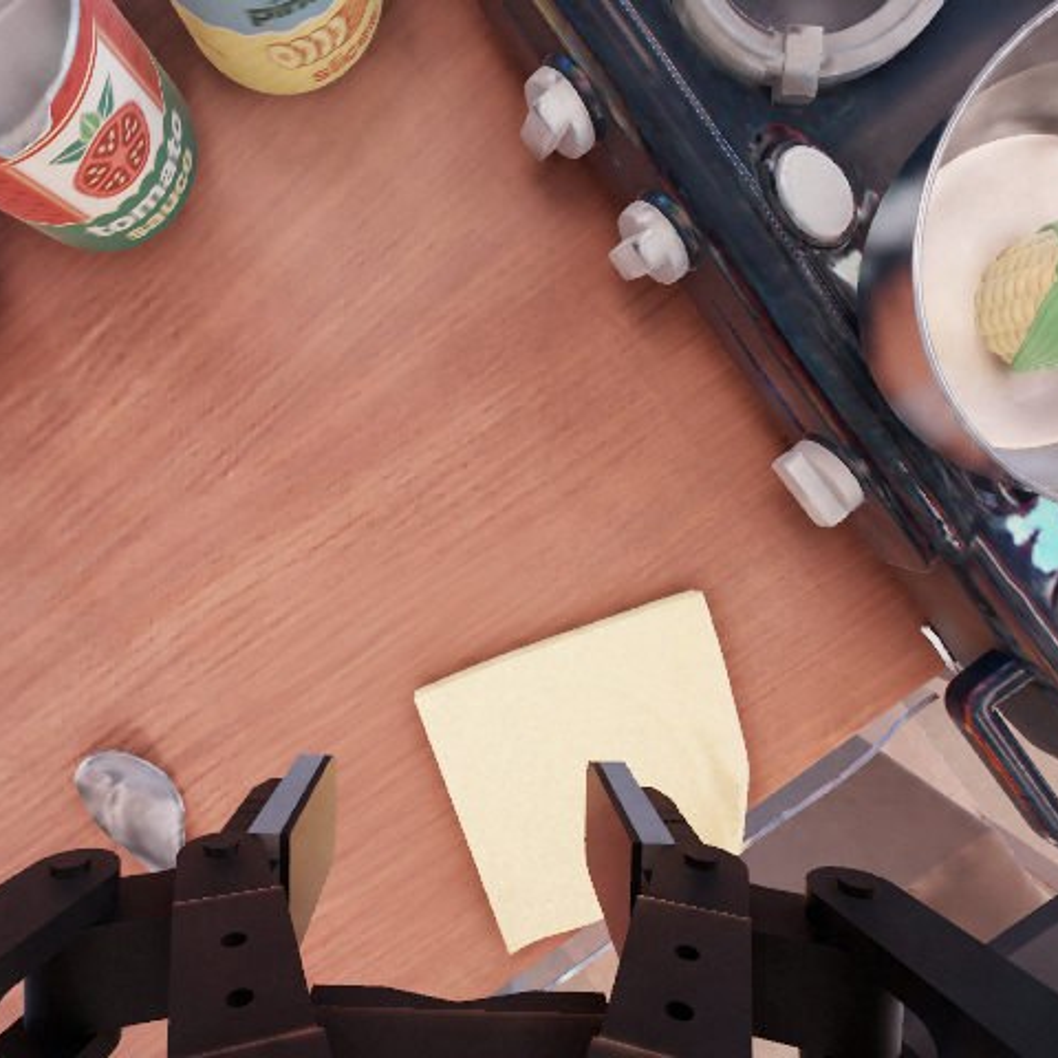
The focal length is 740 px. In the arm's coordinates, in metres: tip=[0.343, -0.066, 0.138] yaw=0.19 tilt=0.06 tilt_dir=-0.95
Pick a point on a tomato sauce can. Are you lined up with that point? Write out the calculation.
Tomato sauce can: pixel (109, 184)
Spot straight below the gripper: (453, 648)
Error right in the picture ~ -0.098 m
Error up in the picture ~ 0.141 m
Picture right, in the arm's axes = (cos(yaw), sin(yaw)) = (cos(0.19), sin(0.19)) = (0.982, 0.189)
Picture up, in the arm's axes = (-sin(yaw), cos(yaw)) = (-0.189, 0.982)
Move = error right * picture right + error up * picture up = -0.098 * (0.982, 0.189) + 0.141 * (-0.189, 0.982) = (-0.123, 0.120) m
Goal = tip + move = (0.343, -0.066) + (-0.123, 0.120) = (0.220, 0.054) m
Distance to move = sqrt((-0.123)**2 + 0.120**2) = 0.172 m
Lined up (within 0.02 m)? 0.172 >= 0.02, so no
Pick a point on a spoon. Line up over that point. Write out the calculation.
Spoon: pixel (126, 787)
Spot straight below the gripper: (453, 648)
Error right in the picture ~ -0.117 m
Error up in the picture ~ -0.054 m
Picture right, in the arm's axes = (cos(yaw), sin(yaw)) = (cos(0.19), sin(0.19)) = (0.982, 0.189)
Picture up, in the arm's axes = (-sin(yaw), cos(yaw)) = (-0.189, 0.982)
Move = error right * picture right + error up * picture up = -0.117 * (0.982, 0.189) + (-0.054) * (-0.189, 0.982) = (-0.105, -0.075) m
Goal = tip + move = (0.343, -0.066) + (-0.105, -0.075) = (0.238, -0.141) m
Distance to move = sqrt((-0.105)**2 + (-0.075)**2) = 0.129 m
Lined up before moving (within 0.02 m)? 0.129 >= 0.02, so no
